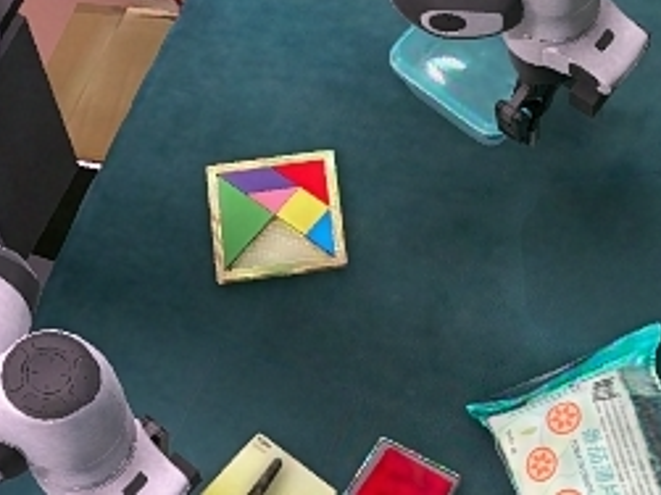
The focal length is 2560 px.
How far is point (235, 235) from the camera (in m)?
2.364
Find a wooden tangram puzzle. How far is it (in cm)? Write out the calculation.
Pixel: (293, 254)
Edge pixels: (211, 224), (339, 208)
Apparent size = √((339 - 211)² + (224 - 208)²) = 129 px
Physical size ≈ 11.9 cm
Depth = focal length × physical size / apparent size = 2560 × 11.9 / 129 = 236.2 cm
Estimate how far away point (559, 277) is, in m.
2.364
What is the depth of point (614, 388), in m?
2.274
